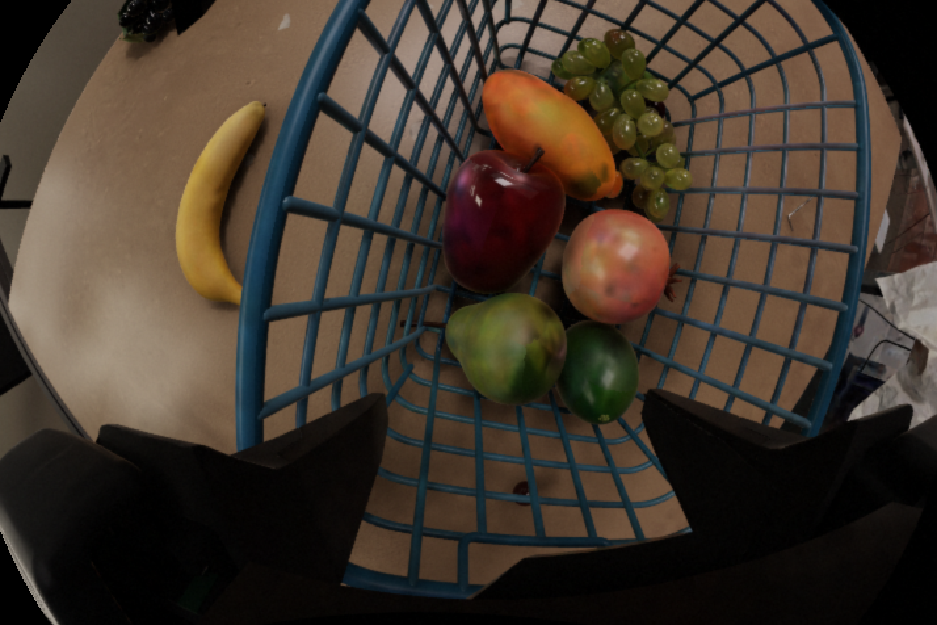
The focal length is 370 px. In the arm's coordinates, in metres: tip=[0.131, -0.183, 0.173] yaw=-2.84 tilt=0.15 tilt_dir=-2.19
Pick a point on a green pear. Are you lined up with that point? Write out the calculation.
Green pear: at (507, 351)
Where the gripper would land: (483, 341)
Error right in the picture ~ 0.012 m
Error up in the picture ~ -0.004 m
Picture right, in the arm's axes = (cos(yaw), sin(yaw)) = (cos(-2.84), sin(-2.84)) = (-0.955, -0.297)
Picture up, in the arm's axes = (-sin(yaw), cos(yaw)) = (0.297, -0.955)
Move = error right * picture right + error up * picture up = 0.012 * (-0.955, -0.297) + (-0.004) * (0.297, -0.955) = (-0.013, 0.000) m
New position = tip + move = (0.131, -0.183) + (-0.013, 0.000) = (0.118, -0.183) m
Length of the move = sqrt((-0.013)**2 + 0.000**2) = 0.013 m
Lined up (within 0.02 m)? 0.013 < 0.02, so yes
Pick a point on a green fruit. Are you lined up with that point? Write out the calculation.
Green fruit: at (591, 364)
Where the gripper would land: (483, 341)
Error right in the picture ~ 0.066 m
Error up in the picture ~ -0.016 m
Picture right, in the arm's axes = (cos(yaw), sin(yaw)) = (cos(-2.84), sin(-2.84)) = (-0.955, -0.297)
Picture up, in the arm's axes = (-sin(yaw), cos(yaw)) = (0.297, -0.955)
Move = error right * picture right + error up * picture up = 0.066 * (-0.955, -0.297) + (-0.016) * (0.297, -0.955) = (-0.068, -0.004) m
New position = tip + move = (0.131, -0.183) + (-0.068, -0.004) = (0.063, -0.187) m
Length of the move = sqrt((-0.068)**2 + (-0.004)**2) = 0.068 m
Lined up (within 0.02 m)? 0.068 >= 0.02, so no
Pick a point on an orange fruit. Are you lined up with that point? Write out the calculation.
Orange fruit: at (583, 173)
Where the gripper would land: (483, 341)
Error right in the picture ~ 0.063 m
Error up in the picture ~ 0.099 m
Picture right, in the arm's axes = (cos(yaw), sin(yaw)) = (cos(-2.84), sin(-2.84)) = (-0.955, -0.297)
Picture up, in the arm's axes = (-sin(yaw), cos(yaw)) = (0.297, -0.955)
Move = error right * picture right + error up * picture up = 0.063 * (-0.955, -0.297) + 0.099 * (0.297, -0.955) = (-0.031, -0.113) m
New position = tip + move = (0.131, -0.183) + (-0.031, -0.113) = (0.100, -0.296) m
Length of the move = sqrt((-0.031)**2 + (-0.113)**2) = 0.117 m
Lined up (within 0.02 m)? 0.117 >= 0.02, so no
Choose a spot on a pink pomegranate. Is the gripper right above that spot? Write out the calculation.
Pink pomegranate: at (597, 281)
Where the gripper would land: (483, 341)
Error right in the picture ~ 0.067 m
Error up in the picture ~ 0.034 m
Picture right, in the arm's axes = (cos(yaw), sin(yaw)) = (cos(-2.84), sin(-2.84)) = (-0.955, -0.297)
Picture up, in the arm's axes = (-sin(yaw), cos(yaw)) = (0.297, -0.955)
Move = error right * picture right + error up * picture up = 0.067 * (-0.955, -0.297) + 0.034 * (0.297, -0.955) = (-0.054, -0.052) m
New position = tip + move = (0.131, -0.183) + (-0.054, -0.052) = (0.077, -0.235) m
Length of the move = sqrt((-0.054)**2 + (-0.052)**2) = 0.075 m
Lined up (within 0.02 m)? 0.075 >= 0.02, so no
